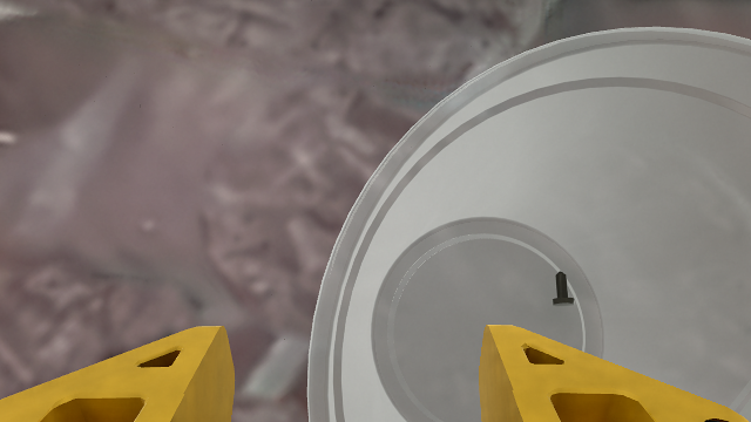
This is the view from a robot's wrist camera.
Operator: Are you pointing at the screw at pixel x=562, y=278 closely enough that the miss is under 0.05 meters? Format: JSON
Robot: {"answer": false}
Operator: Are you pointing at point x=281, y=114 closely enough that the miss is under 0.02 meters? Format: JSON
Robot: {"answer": false}
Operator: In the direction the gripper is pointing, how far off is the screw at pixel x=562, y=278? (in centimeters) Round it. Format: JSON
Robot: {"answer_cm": 9}
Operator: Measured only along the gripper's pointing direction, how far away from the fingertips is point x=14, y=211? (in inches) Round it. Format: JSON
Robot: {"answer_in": 4}
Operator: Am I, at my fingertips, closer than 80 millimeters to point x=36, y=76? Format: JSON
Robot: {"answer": false}
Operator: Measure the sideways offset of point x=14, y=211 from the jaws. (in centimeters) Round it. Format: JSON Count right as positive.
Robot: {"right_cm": -13}
